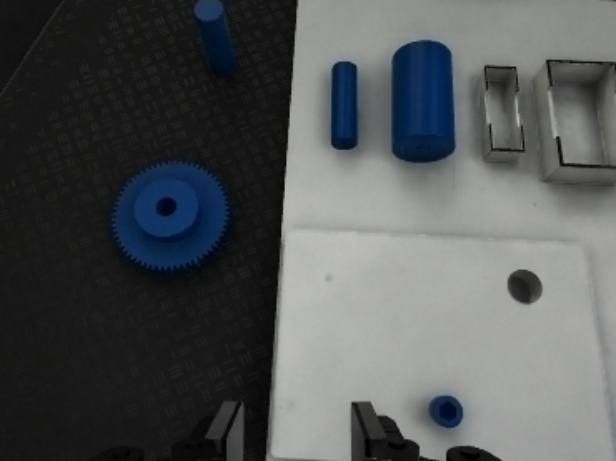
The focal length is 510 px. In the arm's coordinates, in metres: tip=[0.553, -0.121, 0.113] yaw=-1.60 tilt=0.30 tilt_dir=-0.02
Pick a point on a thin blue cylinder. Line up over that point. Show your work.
Thin blue cylinder: at (345, 104)
Spot straight below the gripper: (298, 426)
Offset right in the image ~ 0.025 m
Offset up in the image ~ 0.164 m
Image right, in the arm's axes = (cos(yaw), sin(yaw)) = (cos(-1.60), sin(-1.60)) = (-0.029, -1.000)
Image up, in the arm's axes = (-sin(yaw), cos(yaw)) = (1.000, -0.029)
Move = offset right * image right + offset up * image up = 0.025 * (-0.029, -1.000) + 0.164 * (1.000, -0.029) = (0.163, -0.030) m
New position = tip + move = (0.553, -0.121) + (0.163, -0.030) = (0.716, -0.151) m
Distance to move = sqrt(0.163**2 + (-0.030)**2) = 0.166 m
Already lined up (within 0.02 m)? 0.166 >= 0.02, so no
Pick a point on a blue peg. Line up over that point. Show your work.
Blue peg: at (215, 32)
Spot straight below the gripper: (298, 426)
Offset right in the image ~ -0.045 m
Offset up in the image ~ 0.197 m
Image right, in the arm's axes = (cos(yaw), sin(yaw)) = (cos(-1.60), sin(-1.60)) = (-0.029, -1.000)
Image up, in the arm's axes = (-sin(yaw), cos(yaw)) = (1.000, -0.029)
Move = offset right * image right + offset up * image up = -0.045 * (-0.029, -1.000) + 0.197 * (1.000, -0.029) = (0.198, 0.039) m
New position = tip + move = (0.553, -0.121) + (0.198, 0.039) = (0.751, -0.082) m
Distance to move = sqrt(0.198**2 + 0.039**2) = 0.202 m
Already lined up (within 0.02 m)? 0.202 >= 0.02, so no
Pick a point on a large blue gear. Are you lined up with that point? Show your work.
Large blue gear: at (167, 247)
Spot straight below the gripper: (298, 426)
Offset right in the image ~ -0.069 m
Offset up in the image ~ 0.085 m
Image right, in the arm's axes = (cos(yaw), sin(yaw)) = (cos(-1.60), sin(-1.60)) = (-0.029, -1.000)
Image up, in the arm's axes = (-sin(yaw), cos(yaw)) = (1.000, -0.029)
Move = offset right * image right + offset up * image up = -0.069 * (-0.029, -1.000) + 0.085 * (1.000, -0.029) = (0.087, 0.067) m
New position = tip + move = (0.553, -0.121) + (0.087, 0.067) = (0.640, -0.054) m
Distance to move = sqrt(0.087**2 + 0.067**2) = 0.110 m
Lined up (within 0.02 m)? 0.110 >= 0.02, so no
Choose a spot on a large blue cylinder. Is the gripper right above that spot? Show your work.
Large blue cylinder: at (435, 117)
Spot straight below the gripper: (298, 426)
Offset right in the image ~ 0.070 m
Offset up in the image ~ 0.145 m
Image right, in the arm's axes = (cos(yaw), sin(yaw)) = (cos(-1.60), sin(-1.60)) = (-0.029, -1.000)
Image up, in the arm's axes = (-sin(yaw), cos(yaw)) = (1.000, -0.029)
Move = offset right * image right + offset up * image up = 0.070 * (-0.029, -1.000) + 0.145 * (1.000, -0.029) = (0.143, -0.074) m
New position = tip + move = (0.553, -0.121) + (0.143, -0.074) = (0.696, -0.195) m
Distance to move = sqrt(0.143**2 + (-0.074)**2) = 0.161 m
Lined up (within 0.02 m)? 0.161 >= 0.02, so no
